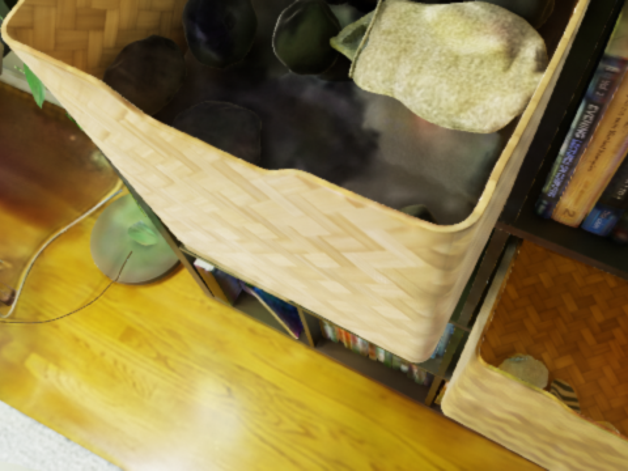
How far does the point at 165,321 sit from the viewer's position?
177.1 cm

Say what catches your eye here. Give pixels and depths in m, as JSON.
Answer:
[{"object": "tan basket", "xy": [355, 259], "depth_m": 0.366}, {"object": "slim dark book", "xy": [602, 93], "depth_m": 0.440}]

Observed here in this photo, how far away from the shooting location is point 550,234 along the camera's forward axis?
1.976 feet

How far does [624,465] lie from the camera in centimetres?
61.7

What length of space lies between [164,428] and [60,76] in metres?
1.451

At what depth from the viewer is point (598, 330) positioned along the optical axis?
89.7 cm

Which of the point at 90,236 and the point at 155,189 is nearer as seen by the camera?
the point at 155,189

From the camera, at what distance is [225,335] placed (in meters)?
1.732

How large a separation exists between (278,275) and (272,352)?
1.210 metres

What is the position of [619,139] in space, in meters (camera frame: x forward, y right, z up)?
(0.472, 0.252, 0.079)

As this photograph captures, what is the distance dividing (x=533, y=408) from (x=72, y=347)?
1.511 meters

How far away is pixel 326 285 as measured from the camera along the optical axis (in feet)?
1.522

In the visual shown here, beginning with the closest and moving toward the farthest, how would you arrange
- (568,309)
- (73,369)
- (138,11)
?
1. (138,11)
2. (568,309)
3. (73,369)

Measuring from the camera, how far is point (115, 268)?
183.5cm

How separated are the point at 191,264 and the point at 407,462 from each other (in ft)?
2.553

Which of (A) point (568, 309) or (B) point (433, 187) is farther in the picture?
(A) point (568, 309)

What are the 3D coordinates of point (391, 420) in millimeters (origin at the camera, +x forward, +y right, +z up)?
(1578, 214, -508)

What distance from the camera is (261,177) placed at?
0.322 meters
